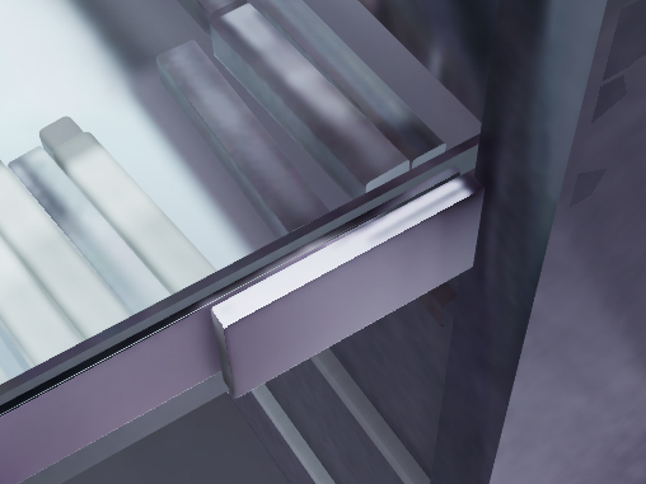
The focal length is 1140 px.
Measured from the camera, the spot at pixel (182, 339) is 30.9 cm away.
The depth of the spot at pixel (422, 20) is 32.3 cm.
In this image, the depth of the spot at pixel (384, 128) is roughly 39.0 cm.
